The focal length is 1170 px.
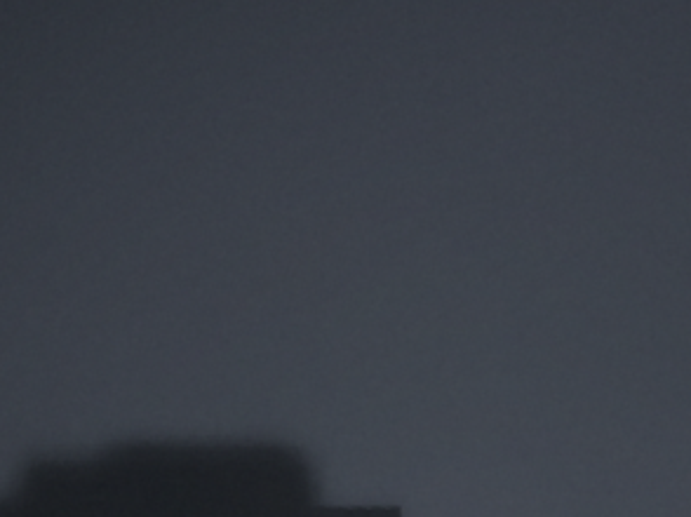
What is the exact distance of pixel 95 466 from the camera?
272 millimetres

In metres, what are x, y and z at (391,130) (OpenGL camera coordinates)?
(0.012, 0.033, -0.305)

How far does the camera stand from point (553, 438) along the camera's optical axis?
0.901 feet

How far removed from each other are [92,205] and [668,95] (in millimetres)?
152

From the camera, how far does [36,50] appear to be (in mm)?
315

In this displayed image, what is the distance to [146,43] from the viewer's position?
31.6 centimetres

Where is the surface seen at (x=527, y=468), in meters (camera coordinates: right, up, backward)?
(0.043, -0.049, -0.272)

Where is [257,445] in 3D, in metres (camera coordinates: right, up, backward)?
(-0.021, -0.044, -0.274)

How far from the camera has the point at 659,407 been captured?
0.910ft

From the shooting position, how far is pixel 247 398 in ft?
0.91

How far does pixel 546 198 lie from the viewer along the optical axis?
0.978ft

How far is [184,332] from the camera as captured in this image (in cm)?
28.5

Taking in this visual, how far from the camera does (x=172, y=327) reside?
0.936ft
